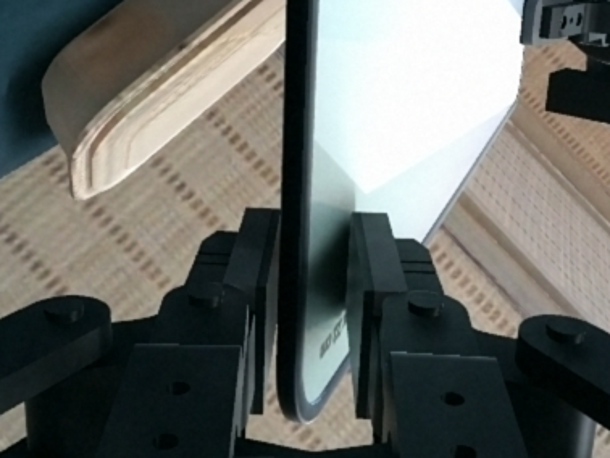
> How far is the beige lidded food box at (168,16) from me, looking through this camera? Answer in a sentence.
The camera sees the beige lidded food box at (168,16) at a depth of 39.0 cm.
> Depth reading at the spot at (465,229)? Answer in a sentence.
Relative to the camera, the spot at (465,229) sits at a depth of 75.0 cm.
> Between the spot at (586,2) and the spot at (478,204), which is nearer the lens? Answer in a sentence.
Of the spot at (478,204) and the spot at (586,2), the one in front from the camera's view is the spot at (586,2).
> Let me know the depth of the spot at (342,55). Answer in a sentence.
The camera sees the spot at (342,55) at a depth of 13.8 cm.
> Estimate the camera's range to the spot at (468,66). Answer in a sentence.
Relative to the camera, the spot at (468,66) sits at a depth of 25.6 cm.
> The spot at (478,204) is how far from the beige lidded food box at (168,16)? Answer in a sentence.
The spot at (478,204) lies at a distance from the beige lidded food box at (168,16) of about 44.8 cm.
